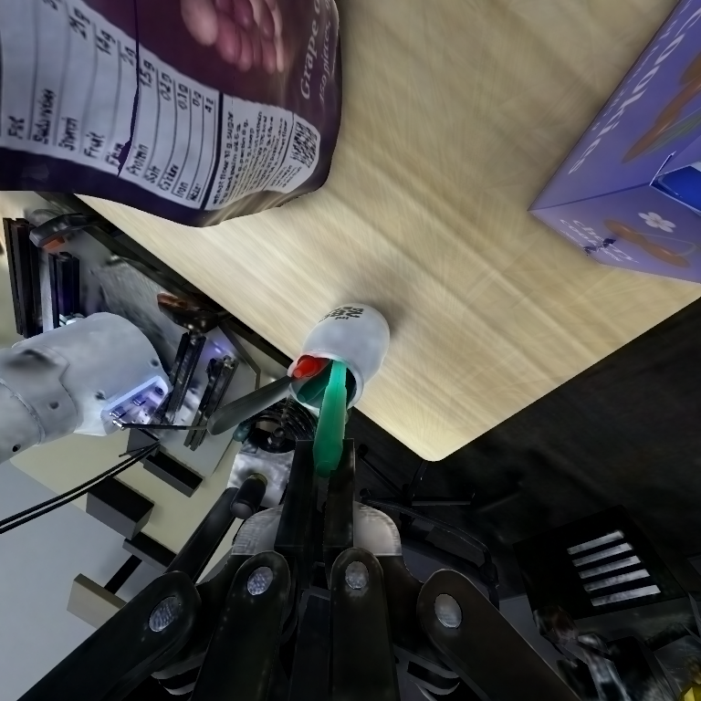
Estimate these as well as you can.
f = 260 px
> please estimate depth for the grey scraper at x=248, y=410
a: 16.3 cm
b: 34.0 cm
a: 16.3 cm
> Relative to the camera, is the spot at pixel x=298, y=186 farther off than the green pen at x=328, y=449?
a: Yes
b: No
a: Yes
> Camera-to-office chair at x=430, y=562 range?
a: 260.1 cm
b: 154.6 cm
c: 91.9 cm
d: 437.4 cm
c: 91.9 cm
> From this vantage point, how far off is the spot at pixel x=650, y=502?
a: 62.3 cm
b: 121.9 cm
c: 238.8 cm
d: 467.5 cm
b: 121.9 cm
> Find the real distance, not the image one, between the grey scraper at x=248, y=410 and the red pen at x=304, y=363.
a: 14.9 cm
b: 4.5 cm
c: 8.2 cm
b: 4.5 cm
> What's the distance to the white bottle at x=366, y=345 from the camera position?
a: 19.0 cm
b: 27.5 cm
a: 19.0 cm
